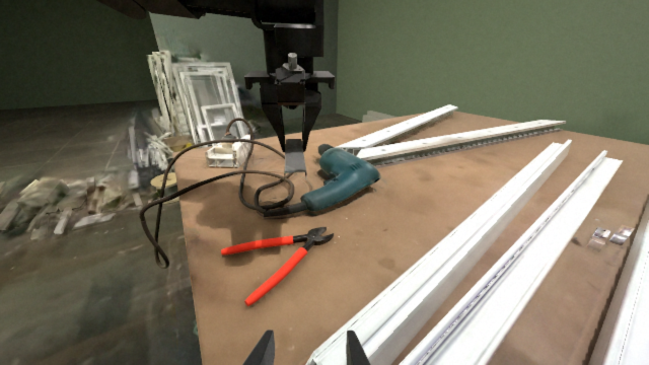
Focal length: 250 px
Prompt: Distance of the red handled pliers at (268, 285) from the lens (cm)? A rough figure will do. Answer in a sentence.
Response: The distance between the lens and the red handled pliers at (268, 285) is 27 cm.

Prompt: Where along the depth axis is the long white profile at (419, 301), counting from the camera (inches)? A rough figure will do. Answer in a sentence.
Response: The long white profile at (419, 301) is at a depth of 8 in.

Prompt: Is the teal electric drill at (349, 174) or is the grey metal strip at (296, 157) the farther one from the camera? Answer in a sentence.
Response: For the teal electric drill at (349, 174) versus the grey metal strip at (296, 157), the deeper object is the teal electric drill.

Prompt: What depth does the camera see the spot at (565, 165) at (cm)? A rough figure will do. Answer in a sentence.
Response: The spot at (565, 165) has a depth from the camera of 59 cm.

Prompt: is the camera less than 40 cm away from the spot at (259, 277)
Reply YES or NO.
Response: YES

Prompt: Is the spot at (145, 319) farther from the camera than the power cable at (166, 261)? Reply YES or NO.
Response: YES

